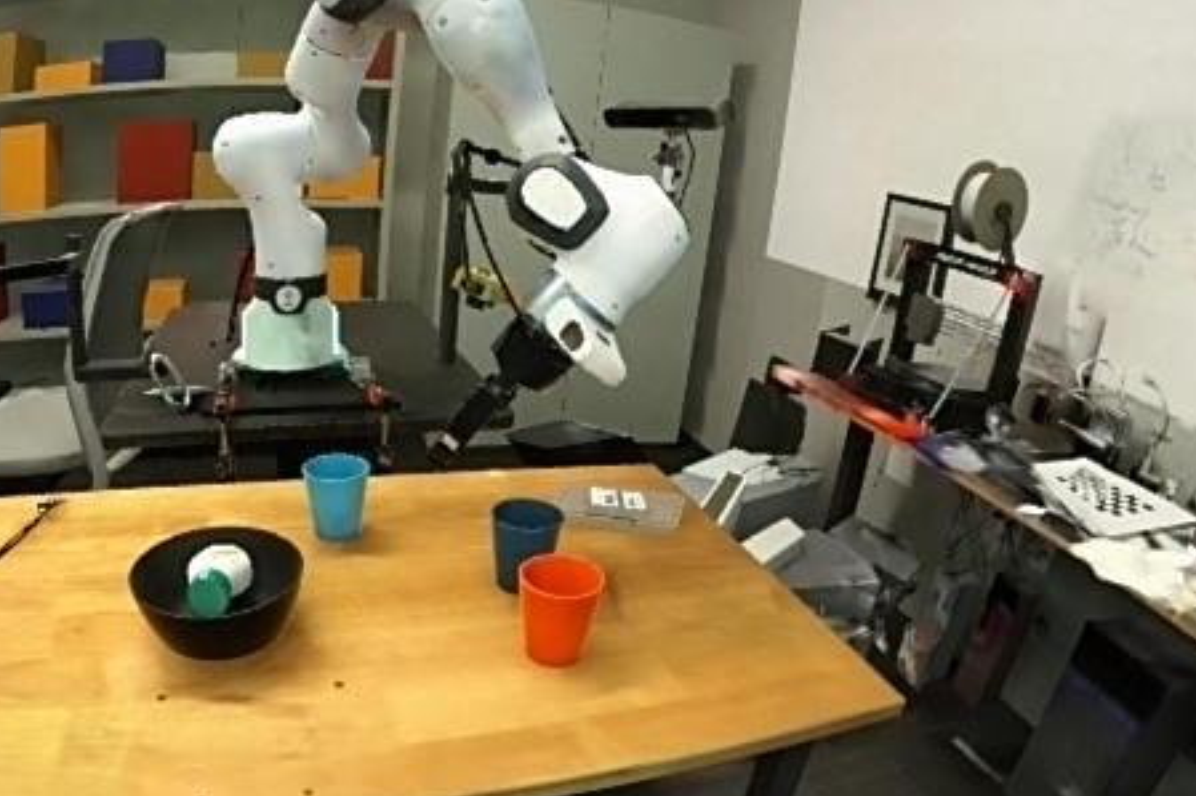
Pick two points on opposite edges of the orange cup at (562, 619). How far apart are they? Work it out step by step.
Actual size: about 10.7 cm
Endpoints: (562, 554), (562, 667)
Size in pixels = 667 - 554 = 113 px
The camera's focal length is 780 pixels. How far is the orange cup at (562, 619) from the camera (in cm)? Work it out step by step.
Distance from the camera = focal length * actual size / size in pixels = 780 * 10.7 / 113 = 73.9 cm
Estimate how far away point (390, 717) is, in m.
0.62
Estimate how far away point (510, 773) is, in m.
0.58
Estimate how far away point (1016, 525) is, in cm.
187.9
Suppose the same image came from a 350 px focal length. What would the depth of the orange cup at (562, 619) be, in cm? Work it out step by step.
Distance from the camera = focal length * actual size / size in pixels = 350 * 10.7 / 113 = 33.1 cm
